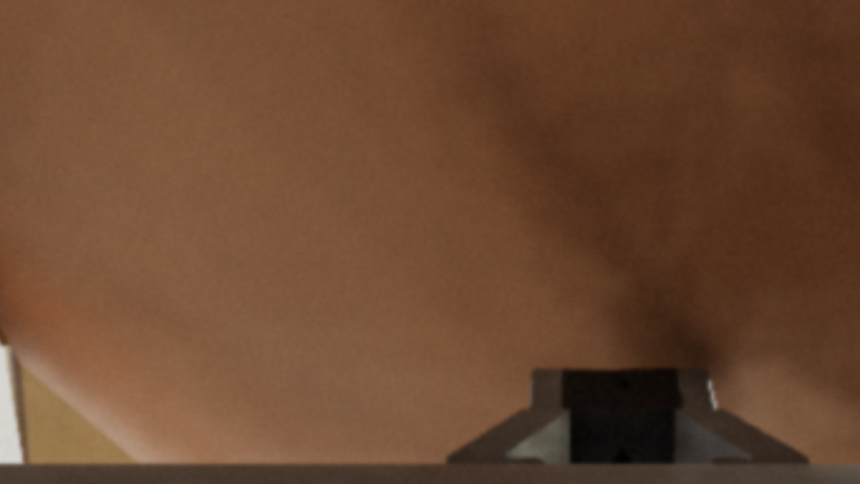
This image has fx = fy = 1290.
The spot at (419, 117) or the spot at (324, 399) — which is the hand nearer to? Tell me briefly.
The spot at (419, 117) is nearest.
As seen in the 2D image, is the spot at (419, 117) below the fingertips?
No.
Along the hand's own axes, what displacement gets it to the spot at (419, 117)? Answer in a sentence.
It's 0.034 m to the left, 0.046 m up and 0.014 m forward.
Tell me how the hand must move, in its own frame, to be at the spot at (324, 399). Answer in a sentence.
Move the gripper 0.075 m to the left, 0.059 m down and 0.119 m forward.
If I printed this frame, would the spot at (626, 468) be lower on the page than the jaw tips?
Yes.
